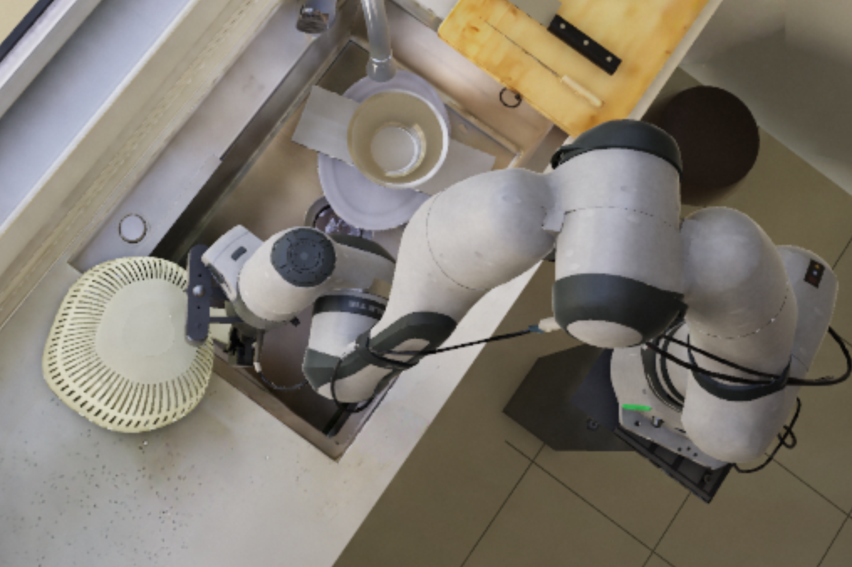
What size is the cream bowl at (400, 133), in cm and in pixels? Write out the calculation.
Real size ≈ 15.4 cm
Edges: (397, 88), (397, 189)
Apparent size = 189 - 88 = 101 px
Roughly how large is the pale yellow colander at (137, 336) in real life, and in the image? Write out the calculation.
Real size ≈ 22.8 cm
Edges: (97, 424), (172, 263)
Apparent size = √((172 - 97)² + (424 - 263)²) = 178 px
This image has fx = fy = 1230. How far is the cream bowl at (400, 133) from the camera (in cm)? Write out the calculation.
Depth = focal length · real size / apparent size = 1230 · 15.4 / 101 = 187.5 cm
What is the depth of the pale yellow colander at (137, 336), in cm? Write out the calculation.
Depth = focal length · real size / apparent size = 1230 · 22.8 / 178 = 157.6 cm
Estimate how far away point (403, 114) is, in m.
1.911
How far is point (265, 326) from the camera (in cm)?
147.3
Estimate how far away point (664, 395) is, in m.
1.551
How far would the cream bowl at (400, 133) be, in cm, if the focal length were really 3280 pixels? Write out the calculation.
Depth = focal length · real size / apparent size = 3280 · 15.4 / 101 = 500.1 cm
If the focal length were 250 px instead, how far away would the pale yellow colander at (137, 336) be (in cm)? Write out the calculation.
Depth = focal length · real size / apparent size = 250 · 22.8 / 178 = 32.0 cm
